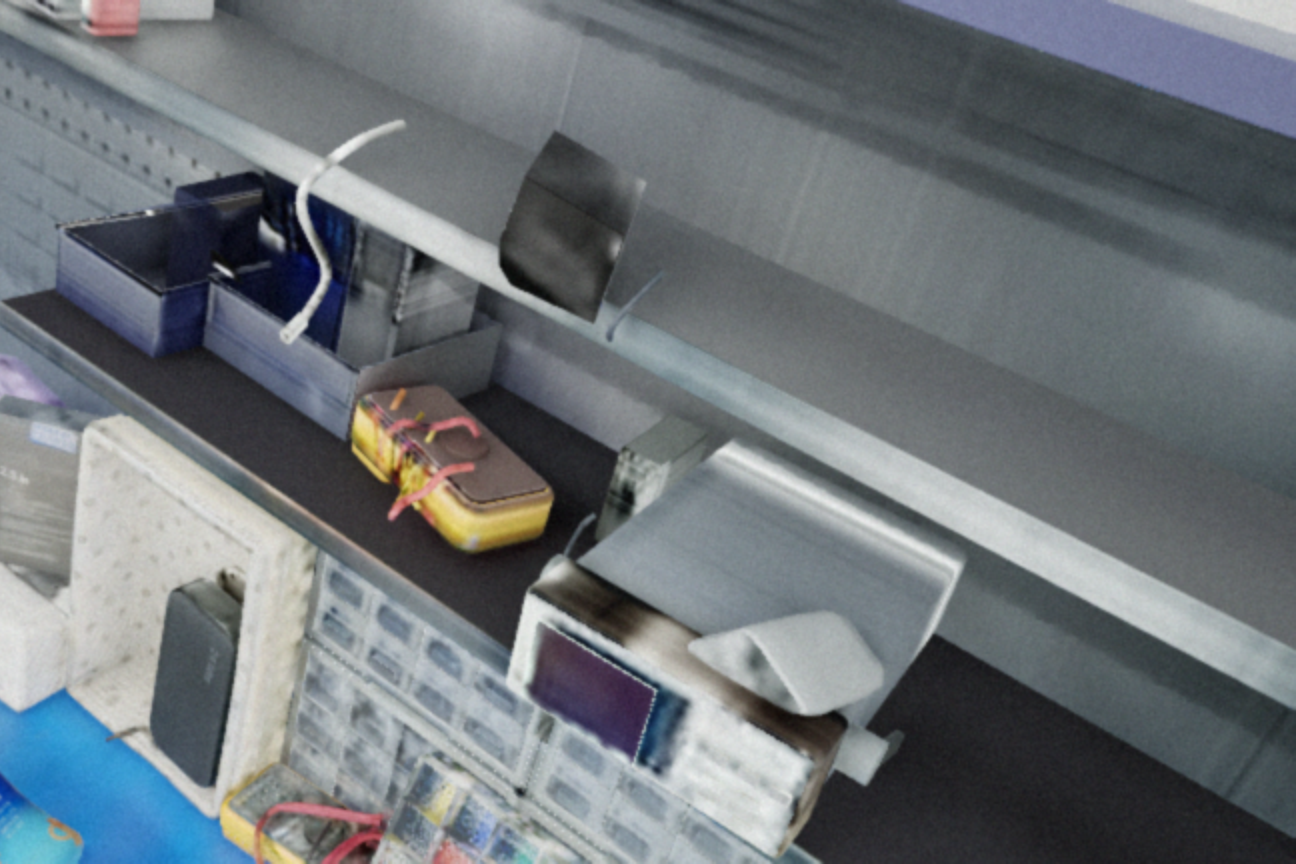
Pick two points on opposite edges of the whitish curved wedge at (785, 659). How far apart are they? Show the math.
Physical size ≈ 5.9 cm
Endpoints: (776, 619), (799, 713)
Apparent size = √((799 − 776)² + (713 − 619)²) = 97 px
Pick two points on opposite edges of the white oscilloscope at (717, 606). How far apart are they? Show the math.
Physical size ≈ 20.8 cm
Endpoints: (608, 536), (877, 708)
Apparent size = √((877 − 608)² + (708 − 536)²) = 319 px
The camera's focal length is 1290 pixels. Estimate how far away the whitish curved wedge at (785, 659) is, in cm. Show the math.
Distance = focal length × physical size ÷ apparent size = 1290 × 5.9 ÷ 97 = 78.5 cm
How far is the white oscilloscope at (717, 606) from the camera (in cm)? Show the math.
Distance = focal length × physical size ÷ apparent size = 1290 × 20.8 ÷ 319 = 84.1 cm
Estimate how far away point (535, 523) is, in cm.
100.9
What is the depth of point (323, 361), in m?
1.088
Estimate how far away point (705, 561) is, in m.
0.881
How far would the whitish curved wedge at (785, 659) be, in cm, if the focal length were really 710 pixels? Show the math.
Distance = focal length × physical size ÷ apparent size = 710 × 5.9 ÷ 97 = 43.2 cm
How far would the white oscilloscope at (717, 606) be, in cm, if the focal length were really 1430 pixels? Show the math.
Distance = focal length × physical size ÷ apparent size = 1430 × 20.8 ÷ 319 = 93.2 cm
